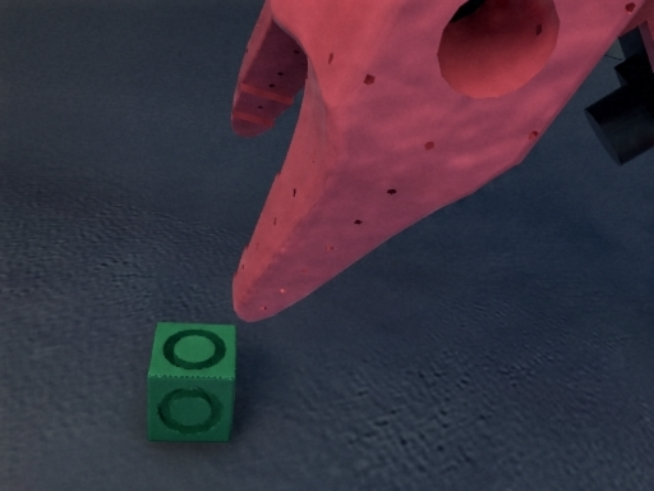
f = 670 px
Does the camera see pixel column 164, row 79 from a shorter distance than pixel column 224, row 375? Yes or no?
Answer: no
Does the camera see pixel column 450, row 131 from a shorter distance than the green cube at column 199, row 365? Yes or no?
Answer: yes
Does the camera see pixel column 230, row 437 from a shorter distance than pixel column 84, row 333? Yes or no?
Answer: yes
